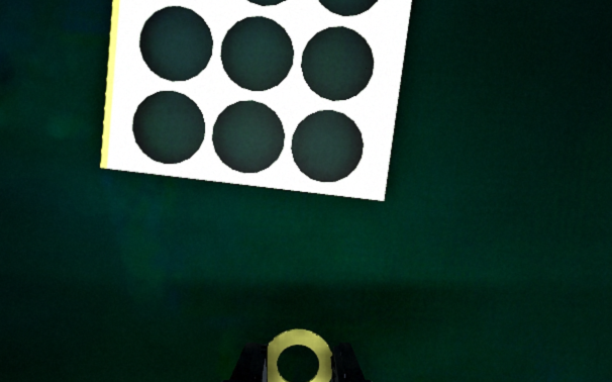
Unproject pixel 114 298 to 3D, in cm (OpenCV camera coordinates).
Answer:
(-7.2, 4.0, 20.2)

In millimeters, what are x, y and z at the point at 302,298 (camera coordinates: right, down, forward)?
(-1, 41, 203)

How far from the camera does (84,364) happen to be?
0.674 feet

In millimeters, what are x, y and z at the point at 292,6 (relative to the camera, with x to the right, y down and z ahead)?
(-5, -63, 185)

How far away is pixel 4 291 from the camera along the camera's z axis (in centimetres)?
20.1

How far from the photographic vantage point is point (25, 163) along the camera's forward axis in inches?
7.66

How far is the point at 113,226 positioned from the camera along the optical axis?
0.650ft

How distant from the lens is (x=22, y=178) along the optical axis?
195 mm

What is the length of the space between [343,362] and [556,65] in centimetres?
12.8

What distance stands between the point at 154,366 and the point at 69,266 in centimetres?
5.0

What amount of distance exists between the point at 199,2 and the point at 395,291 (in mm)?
125

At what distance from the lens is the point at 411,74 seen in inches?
7.58

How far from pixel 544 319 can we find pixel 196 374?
0.135 m

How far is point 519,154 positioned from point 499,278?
47mm

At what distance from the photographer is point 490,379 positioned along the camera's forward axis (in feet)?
0.685

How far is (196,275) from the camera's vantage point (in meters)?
0.201

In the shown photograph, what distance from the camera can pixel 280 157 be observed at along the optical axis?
191 mm

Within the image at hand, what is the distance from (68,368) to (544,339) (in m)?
0.183
